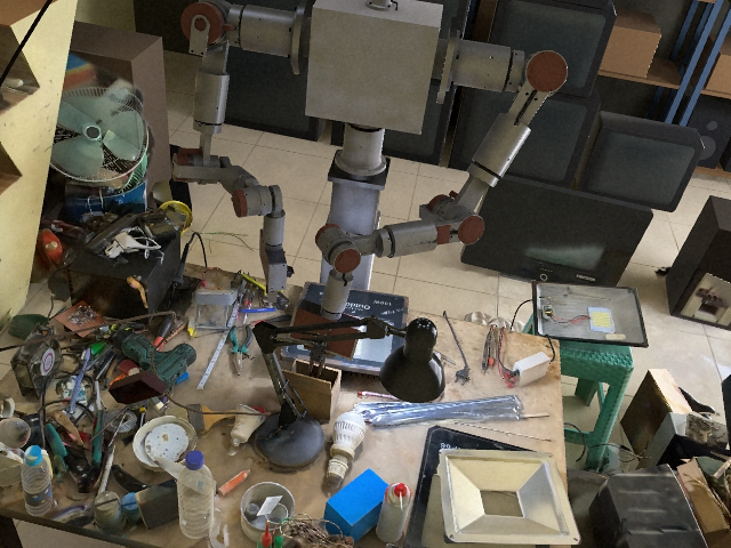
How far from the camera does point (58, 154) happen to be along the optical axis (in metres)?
2.910

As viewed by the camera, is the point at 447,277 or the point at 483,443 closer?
the point at 483,443

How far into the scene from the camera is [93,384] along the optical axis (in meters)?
1.581

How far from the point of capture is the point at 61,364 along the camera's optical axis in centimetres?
162.3

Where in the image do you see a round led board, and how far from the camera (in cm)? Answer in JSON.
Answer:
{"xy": [163, 441], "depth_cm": 146.9}

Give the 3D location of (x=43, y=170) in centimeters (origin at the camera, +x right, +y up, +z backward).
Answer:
(-124.3, 40.0, -266.7)

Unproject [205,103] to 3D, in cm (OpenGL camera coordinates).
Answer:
(-40.5, 43.1, -174.2)

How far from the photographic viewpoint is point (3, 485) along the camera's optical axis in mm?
1346

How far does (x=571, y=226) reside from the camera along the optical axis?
3.056 m

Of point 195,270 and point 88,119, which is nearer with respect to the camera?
point 195,270

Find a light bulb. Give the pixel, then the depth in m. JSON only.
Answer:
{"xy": [347, 438], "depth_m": 1.493}

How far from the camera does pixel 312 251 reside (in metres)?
3.241

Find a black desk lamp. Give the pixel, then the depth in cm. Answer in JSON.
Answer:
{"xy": [300, 446], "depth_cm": 149.8}

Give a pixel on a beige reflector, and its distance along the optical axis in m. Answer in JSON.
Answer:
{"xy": [466, 515], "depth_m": 1.415}

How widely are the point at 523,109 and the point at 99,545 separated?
1.694 m

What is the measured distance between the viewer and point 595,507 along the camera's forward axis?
5.483ft

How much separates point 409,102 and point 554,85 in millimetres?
328

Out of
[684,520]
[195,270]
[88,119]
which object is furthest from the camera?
[88,119]

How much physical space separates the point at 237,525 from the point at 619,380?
1.354m

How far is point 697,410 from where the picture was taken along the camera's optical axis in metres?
2.673

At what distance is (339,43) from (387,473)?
95.7 centimetres

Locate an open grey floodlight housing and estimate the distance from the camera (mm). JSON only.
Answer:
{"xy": [619, 309], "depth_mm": 2309}
